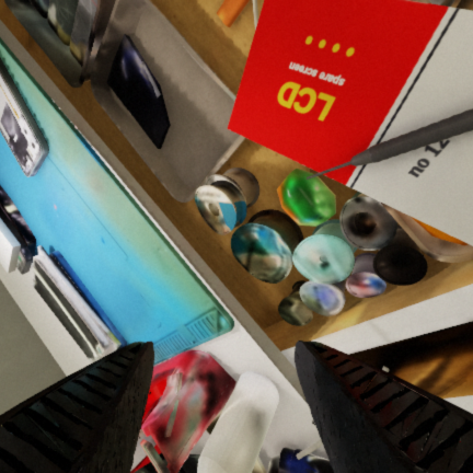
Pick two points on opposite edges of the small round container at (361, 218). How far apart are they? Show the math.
Real size ≈ 3.9 cm
Edges: (345, 202), (387, 245)
Apparent size = √((387 − 345)² + (245 − 202)²) = 60 px
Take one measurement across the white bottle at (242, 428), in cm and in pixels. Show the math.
Real size ≈ 3.5 cm
Edges: (219, 418), (264, 438)
Apparent size = √((264 − 219)² + (438 − 418)²) = 49 px
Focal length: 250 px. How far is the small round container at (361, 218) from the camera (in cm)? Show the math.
Distance = focal length × real size ÷ apparent size = 250 × 3.9 ÷ 60 = 16.2 cm
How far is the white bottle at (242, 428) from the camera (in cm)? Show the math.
Distance = focal length × real size ÷ apparent size = 250 × 3.5 ÷ 49 = 17.9 cm
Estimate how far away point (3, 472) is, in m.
0.037
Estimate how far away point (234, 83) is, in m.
0.227
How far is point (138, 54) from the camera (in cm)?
26.0
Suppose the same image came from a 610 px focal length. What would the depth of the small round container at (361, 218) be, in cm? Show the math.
Distance = focal length × real size ÷ apparent size = 610 × 3.9 ÷ 60 = 39.6 cm
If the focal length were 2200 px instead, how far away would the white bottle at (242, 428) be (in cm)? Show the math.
Distance = focal length × real size ÷ apparent size = 2200 × 3.5 ÷ 49 = 157.1 cm
